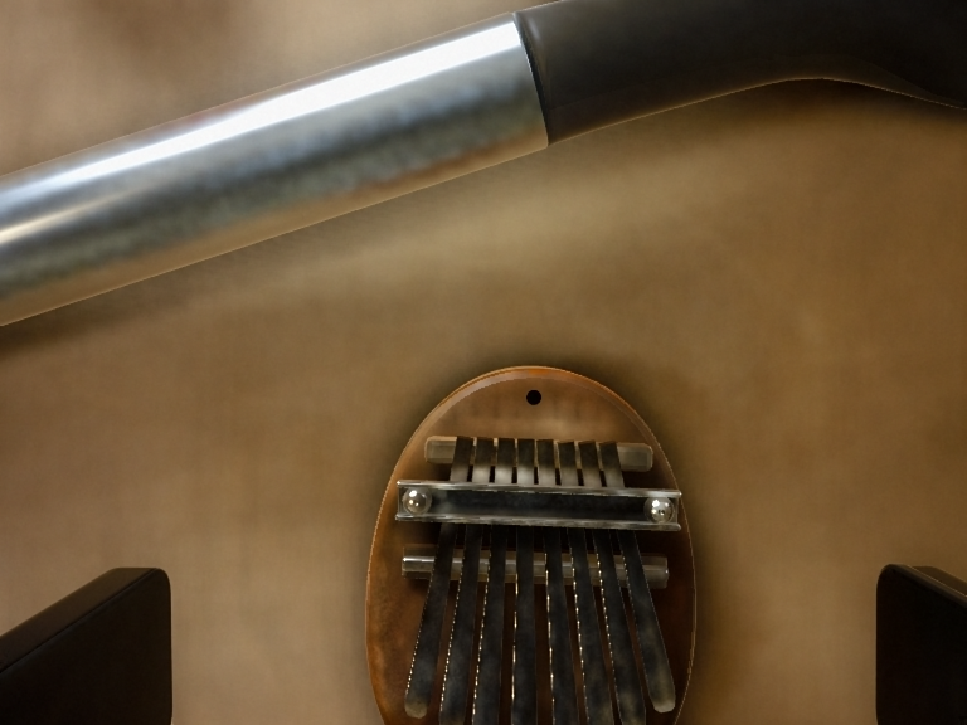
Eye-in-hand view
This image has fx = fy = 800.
To reach pixel (909, 417), the hand has to go right.
Distance from the fingertips to the small brown wooden thumb piano: 1.1 cm.
You point straight at pixel (912, 191) after moving 6.8 cm right and 6.3 cm up.
The gap between the jaw tips and pixel (938, 558) is about 7.8 cm.
Relative to the camera, pixel (909, 417) sits at a depth of 13.8 cm.
